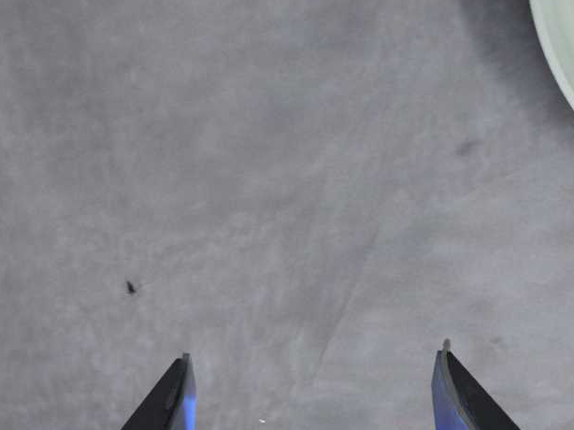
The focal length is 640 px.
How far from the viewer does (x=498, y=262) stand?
0.246 meters

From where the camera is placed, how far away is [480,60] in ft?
0.734

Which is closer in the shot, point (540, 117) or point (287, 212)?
point (540, 117)

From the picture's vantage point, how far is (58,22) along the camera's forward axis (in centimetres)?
23.7

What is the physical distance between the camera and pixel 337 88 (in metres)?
0.233

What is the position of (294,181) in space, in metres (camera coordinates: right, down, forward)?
(0.003, -0.013, 0.246)

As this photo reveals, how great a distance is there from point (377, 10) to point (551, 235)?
10.6cm

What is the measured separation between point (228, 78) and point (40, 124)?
0.078m

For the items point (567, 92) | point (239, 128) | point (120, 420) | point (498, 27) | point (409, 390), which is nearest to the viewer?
point (567, 92)

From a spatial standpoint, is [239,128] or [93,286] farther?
[93,286]

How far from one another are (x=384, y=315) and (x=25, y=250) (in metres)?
0.153

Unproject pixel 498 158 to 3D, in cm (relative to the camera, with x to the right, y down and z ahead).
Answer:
(7.8, -2.1, 23.4)

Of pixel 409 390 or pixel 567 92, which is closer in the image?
pixel 567 92

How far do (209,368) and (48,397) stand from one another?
0.079m

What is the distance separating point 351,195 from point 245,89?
0.057 meters

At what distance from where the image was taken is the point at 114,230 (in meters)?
0.261

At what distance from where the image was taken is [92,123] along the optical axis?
0.248 metres

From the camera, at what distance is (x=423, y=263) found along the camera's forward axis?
25.0cm

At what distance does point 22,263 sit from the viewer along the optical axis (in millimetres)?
271

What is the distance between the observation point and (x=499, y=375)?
261 mm

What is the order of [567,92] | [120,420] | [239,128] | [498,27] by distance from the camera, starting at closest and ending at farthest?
[567,92] < [498,27] < [239,128] < [120,420]

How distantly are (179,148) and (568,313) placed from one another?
0.165 m

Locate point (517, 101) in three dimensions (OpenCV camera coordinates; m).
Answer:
(0.082, -0.041, 0.227)
